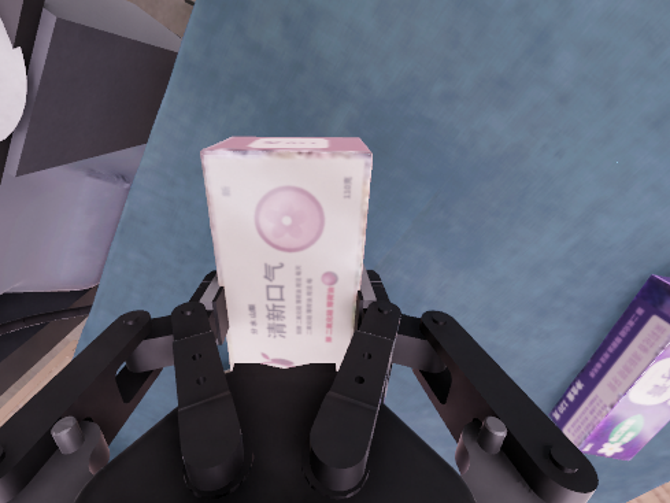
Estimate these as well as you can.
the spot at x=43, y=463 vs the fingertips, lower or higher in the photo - lower
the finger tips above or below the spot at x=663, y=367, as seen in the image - above
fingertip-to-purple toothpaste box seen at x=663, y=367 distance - 33.3 cm
